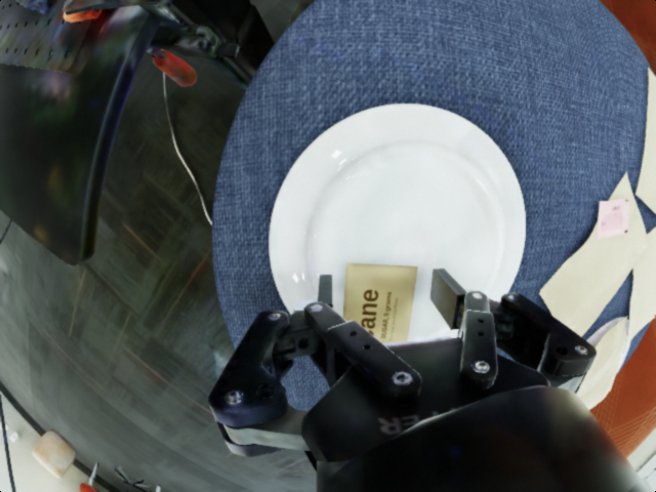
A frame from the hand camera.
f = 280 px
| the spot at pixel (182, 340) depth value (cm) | 105.2 |
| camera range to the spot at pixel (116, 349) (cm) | 109.2 |
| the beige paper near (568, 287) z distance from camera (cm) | 19.2 |
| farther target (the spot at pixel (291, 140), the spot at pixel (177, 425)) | spot at pixel (177, 425) |
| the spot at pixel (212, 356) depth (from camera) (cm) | 106.9 |
